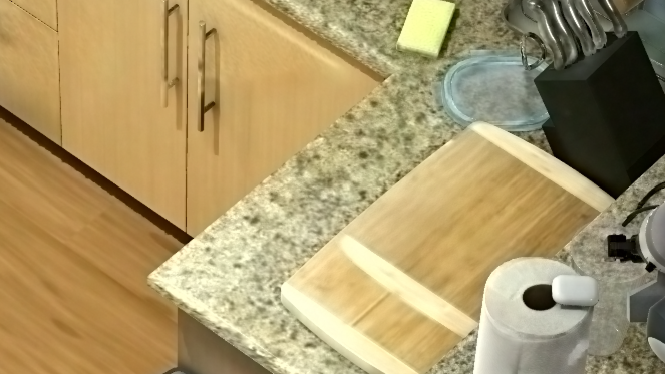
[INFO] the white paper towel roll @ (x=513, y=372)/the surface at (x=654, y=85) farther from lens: The surface at (x=654, y=85).
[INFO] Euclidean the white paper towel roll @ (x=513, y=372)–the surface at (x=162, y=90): 5 ft.
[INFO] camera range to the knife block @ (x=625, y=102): 15 ft.
